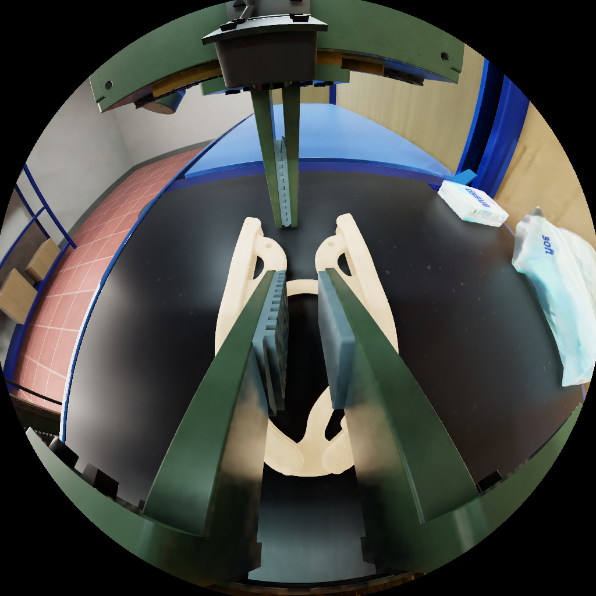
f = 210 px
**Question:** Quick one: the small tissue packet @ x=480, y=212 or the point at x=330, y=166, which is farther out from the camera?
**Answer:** point at x=330, y=166

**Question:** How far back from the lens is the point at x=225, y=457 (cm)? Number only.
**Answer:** 1.8

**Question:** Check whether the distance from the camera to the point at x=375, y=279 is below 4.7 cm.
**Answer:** No

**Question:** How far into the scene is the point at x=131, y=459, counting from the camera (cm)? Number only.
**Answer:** 5.3

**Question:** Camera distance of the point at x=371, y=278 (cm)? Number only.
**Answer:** 8.9

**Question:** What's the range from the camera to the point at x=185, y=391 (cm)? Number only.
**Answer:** 7.4

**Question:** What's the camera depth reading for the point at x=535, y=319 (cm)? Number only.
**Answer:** 8.2

